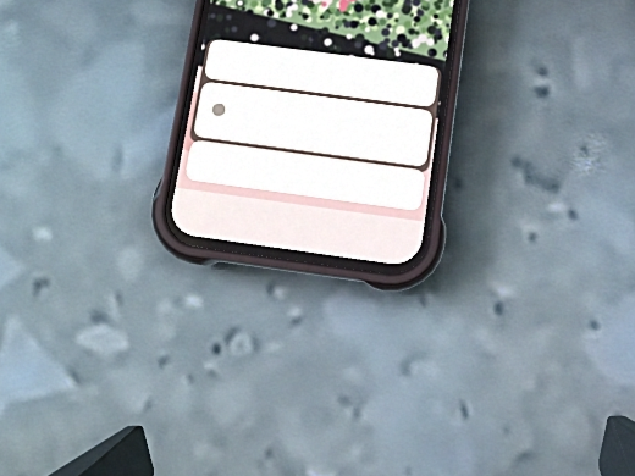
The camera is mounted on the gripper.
camera to the smartphone near (321,3) distance pls
Report lengths in cm. Use a full sentence. -> Measured from the camera, the smartphone near (321,3) is 15.1cm away.
camera to the spot at pixel (247,42) distance pls
Report lengths in cm. Use a full sentence. -> Measured from the camera, the spot at pixel (247,42) is 15.3cm away.
camera to the spot at pixel (330,117) distance pls
Report lengths in cm. Use a full sentence. -> Measured from the camera, the spot at pixel (330,117) is 14.7cm away.
camera to the spot at pixel (250,10) distance pls
Report lengths in cm. Use a full sentence. -> Measured from the camera, the spot at pixel (250,10) is 15.4cm away.
